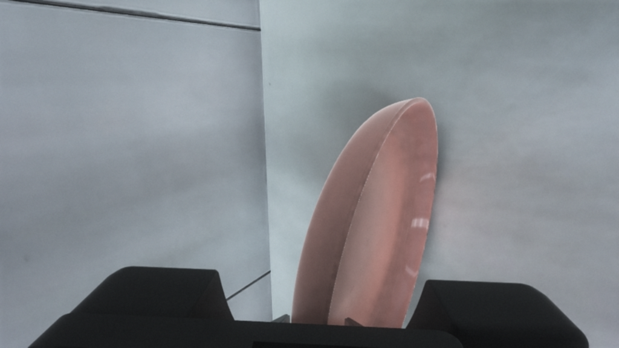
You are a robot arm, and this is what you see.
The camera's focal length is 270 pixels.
Across and up/down, how far is the pink plate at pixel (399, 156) from where the TCP is pointing? [inches]
right by 2.5 and up by 2.5
The pink plate: still ahead of the fingertips after they advance 2in in the direction they face? Return a boolean.
true
What advance is still needed to bring the fingertips level with point (180, 220)? [inches] Just the number.
7.3
Going 2in along the direction the fingers point: short of point (21, 123) still? Return a boolean.
true
Tool tip moves 10in along its heading. Still short of point (195, 221) afterwards? Return a boolean.
false
Is the gripper to the left of point (21, 123) in the image? Return a boolean.
false
